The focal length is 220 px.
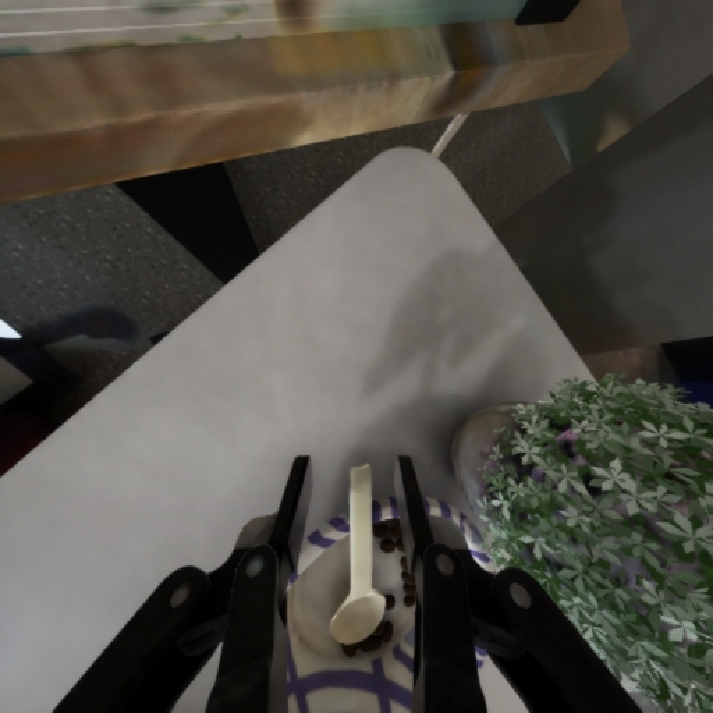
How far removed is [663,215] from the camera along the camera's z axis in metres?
0.374

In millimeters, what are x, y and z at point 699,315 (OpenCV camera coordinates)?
(688, -82, 446)

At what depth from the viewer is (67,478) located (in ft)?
0.365

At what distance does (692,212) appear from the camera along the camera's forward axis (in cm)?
35.7

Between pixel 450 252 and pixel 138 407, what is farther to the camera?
pixel 450 252

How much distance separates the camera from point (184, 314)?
74.7 cm

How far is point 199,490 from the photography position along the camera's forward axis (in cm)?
12.7

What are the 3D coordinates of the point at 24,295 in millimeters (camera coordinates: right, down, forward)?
(-961, -175, 644)

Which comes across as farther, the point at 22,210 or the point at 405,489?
the point at 22,210

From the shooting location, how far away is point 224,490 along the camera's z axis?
0.130m

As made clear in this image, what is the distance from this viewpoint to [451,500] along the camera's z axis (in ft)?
0.560

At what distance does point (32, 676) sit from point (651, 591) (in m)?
0.269

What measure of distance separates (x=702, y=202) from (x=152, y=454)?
0.743m

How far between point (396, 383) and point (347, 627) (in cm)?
16.3

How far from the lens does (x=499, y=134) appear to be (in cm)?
105.9

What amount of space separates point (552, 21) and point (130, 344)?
1030 mm

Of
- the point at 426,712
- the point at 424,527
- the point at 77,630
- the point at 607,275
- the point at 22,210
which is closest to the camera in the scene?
the point at 426,712
